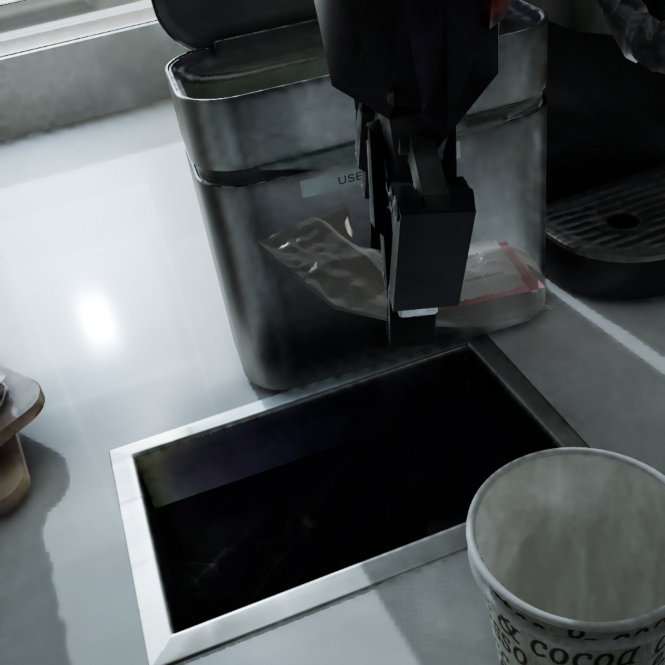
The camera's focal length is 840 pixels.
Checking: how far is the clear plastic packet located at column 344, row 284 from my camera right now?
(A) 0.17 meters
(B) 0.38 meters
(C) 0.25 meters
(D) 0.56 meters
(B) 0.38 meters
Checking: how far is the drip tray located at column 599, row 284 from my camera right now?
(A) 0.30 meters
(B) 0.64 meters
(B) 0.64 meters
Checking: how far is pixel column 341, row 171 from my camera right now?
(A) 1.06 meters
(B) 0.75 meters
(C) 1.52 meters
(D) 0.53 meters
(D) 0.53 meters
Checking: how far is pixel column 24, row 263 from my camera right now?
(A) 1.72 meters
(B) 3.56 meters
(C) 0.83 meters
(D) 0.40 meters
(C) 0.83 meters
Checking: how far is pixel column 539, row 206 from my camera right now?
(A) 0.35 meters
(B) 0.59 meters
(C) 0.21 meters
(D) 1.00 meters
(B) 0.59 meters
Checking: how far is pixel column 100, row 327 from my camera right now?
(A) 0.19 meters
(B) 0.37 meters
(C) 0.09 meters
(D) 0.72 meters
(D) 0.72 meters
